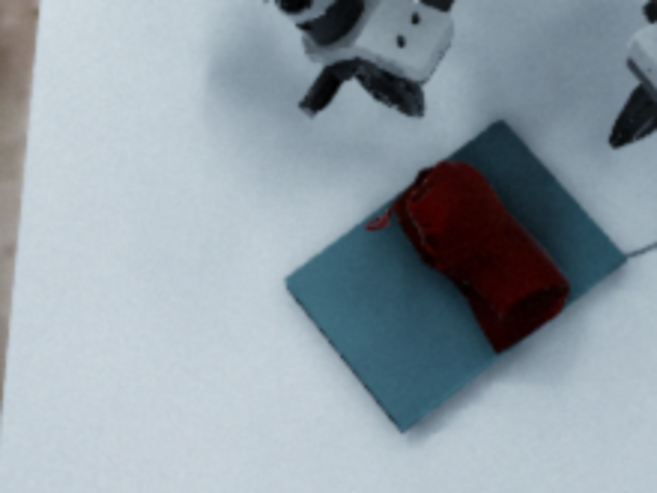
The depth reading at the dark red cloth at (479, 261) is 981 millimetres.
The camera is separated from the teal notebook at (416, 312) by 1004 millimetres.
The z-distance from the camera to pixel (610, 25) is 1089 millimetres.
